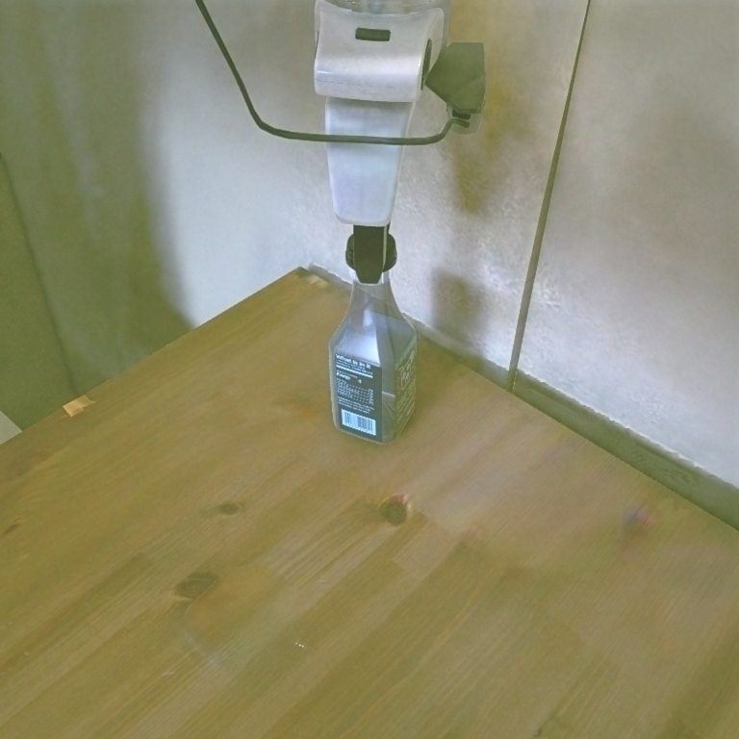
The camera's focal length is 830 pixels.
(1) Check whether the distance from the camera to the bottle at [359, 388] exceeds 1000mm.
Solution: no
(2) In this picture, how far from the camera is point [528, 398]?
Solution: around 885mm
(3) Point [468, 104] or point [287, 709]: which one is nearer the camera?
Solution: point [468, 104]
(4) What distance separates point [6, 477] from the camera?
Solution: around 735mm
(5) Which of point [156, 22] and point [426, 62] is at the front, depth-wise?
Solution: point [426, 62]
